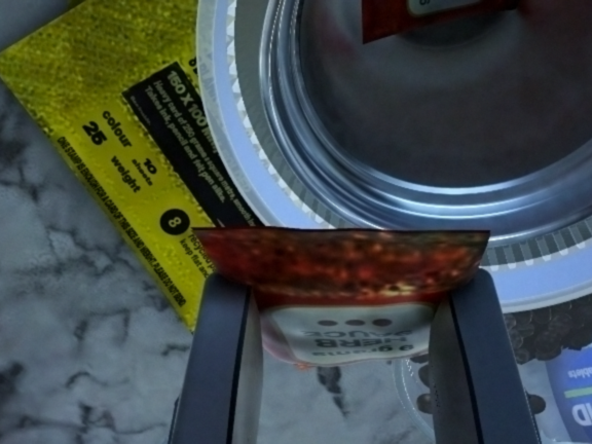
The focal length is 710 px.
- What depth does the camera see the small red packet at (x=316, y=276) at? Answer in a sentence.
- It's roughly 88 millimetres from the lens.
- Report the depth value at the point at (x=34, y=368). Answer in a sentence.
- Its depth is about 396 millimetres.
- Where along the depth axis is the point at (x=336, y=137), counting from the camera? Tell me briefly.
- Estimated at 184 millimetres.
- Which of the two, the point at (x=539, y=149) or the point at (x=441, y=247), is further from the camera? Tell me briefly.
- Looks like the point at (x=539, y=149).
